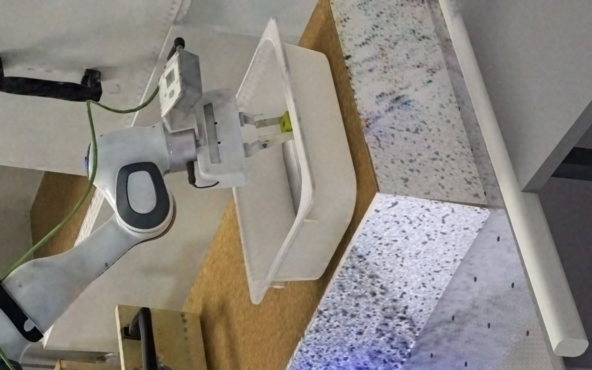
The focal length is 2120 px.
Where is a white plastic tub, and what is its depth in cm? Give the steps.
Location: (277, 238)
Opposite edges: (267, 23), (310, 279)
Size in pixels = √((310 − 267)² + (279 − 23)²) = 260 px
Actual size ≈ 44.2 cm
Distance = focal length × actual size / size in pixels = 2120 × 44.2 / 260 = 360.4 cm
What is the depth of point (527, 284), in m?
3.219
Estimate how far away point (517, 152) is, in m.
3.305
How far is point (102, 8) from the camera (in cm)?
358.8
